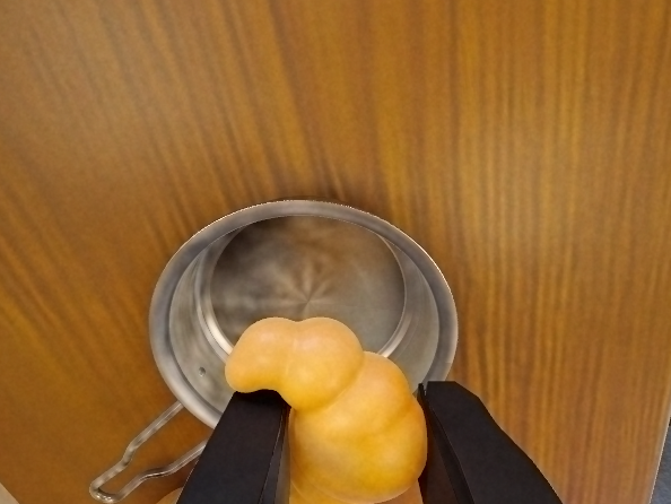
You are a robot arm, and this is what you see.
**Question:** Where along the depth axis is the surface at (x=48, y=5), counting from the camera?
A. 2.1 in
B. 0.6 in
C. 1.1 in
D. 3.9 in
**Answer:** D. 3.9 in

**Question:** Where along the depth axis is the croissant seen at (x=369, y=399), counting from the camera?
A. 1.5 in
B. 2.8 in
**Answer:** B. 2.8 in

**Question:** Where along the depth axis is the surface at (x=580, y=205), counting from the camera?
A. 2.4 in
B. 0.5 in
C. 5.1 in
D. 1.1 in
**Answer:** C. 5.1 in

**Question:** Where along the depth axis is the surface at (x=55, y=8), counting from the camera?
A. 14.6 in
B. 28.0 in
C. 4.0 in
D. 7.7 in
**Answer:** C. 4.0 in

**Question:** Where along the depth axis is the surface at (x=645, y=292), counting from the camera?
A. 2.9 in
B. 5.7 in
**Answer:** B. 5.7 in

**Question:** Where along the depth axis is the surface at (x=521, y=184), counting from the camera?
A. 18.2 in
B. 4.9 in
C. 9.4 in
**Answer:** B. 4.9 in

